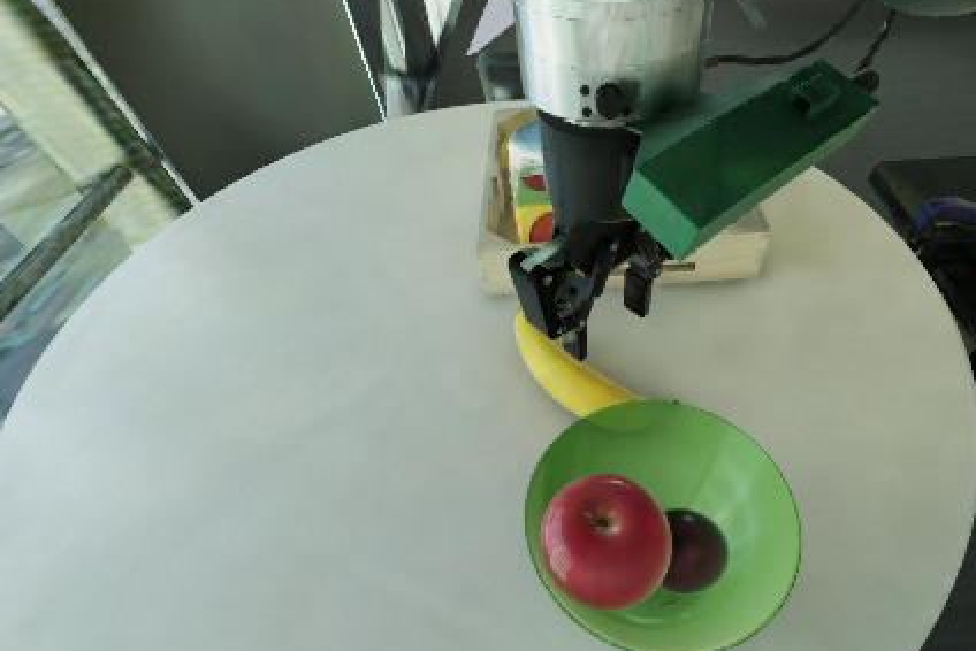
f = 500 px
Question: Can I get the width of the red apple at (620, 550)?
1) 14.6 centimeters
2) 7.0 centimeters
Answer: 2)

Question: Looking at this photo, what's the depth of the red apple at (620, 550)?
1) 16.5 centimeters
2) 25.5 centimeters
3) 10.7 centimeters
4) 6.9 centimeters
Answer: 2)

